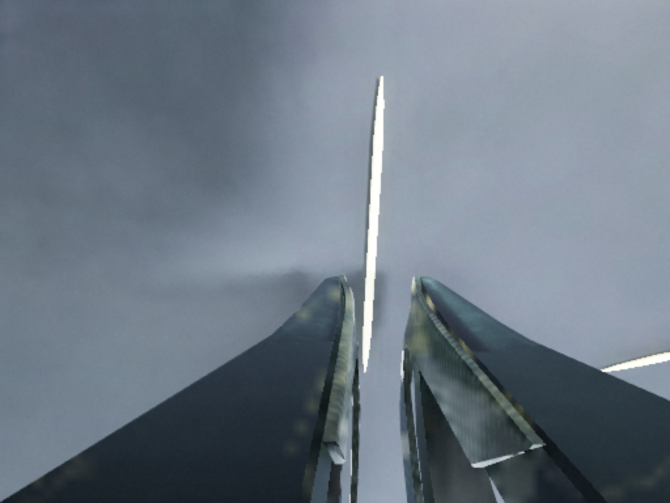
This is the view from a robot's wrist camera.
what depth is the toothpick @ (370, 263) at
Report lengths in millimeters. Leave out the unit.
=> 115
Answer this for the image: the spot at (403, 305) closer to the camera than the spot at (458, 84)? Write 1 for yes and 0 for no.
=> 0
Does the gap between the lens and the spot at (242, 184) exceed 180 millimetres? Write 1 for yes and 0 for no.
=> 0
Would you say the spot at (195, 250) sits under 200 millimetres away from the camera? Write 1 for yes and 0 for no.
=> 1
